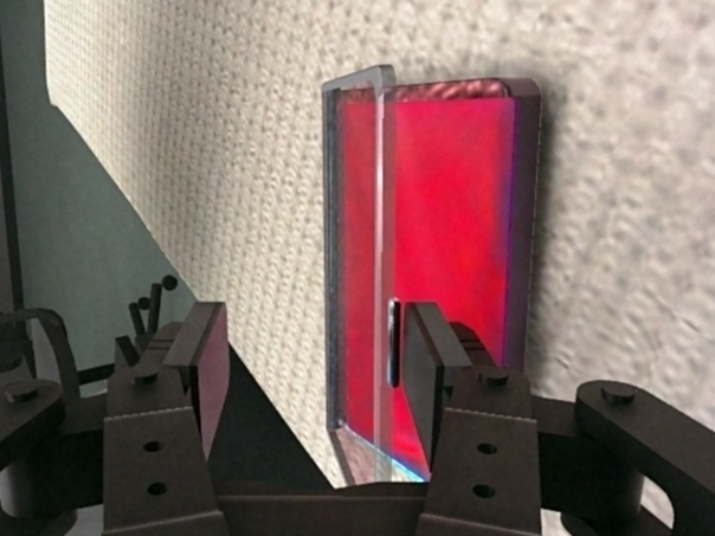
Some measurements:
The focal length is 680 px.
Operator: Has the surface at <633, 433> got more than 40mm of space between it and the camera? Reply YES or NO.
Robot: YES.
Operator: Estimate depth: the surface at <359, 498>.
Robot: It's 85mm away.
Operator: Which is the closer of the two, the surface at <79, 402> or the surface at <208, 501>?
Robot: The surface at <208, 501> is the nearer one.
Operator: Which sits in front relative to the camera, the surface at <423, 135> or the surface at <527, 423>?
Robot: The surface at <527, 423> is closer to the camera.
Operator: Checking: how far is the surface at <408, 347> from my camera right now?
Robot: 151mm.
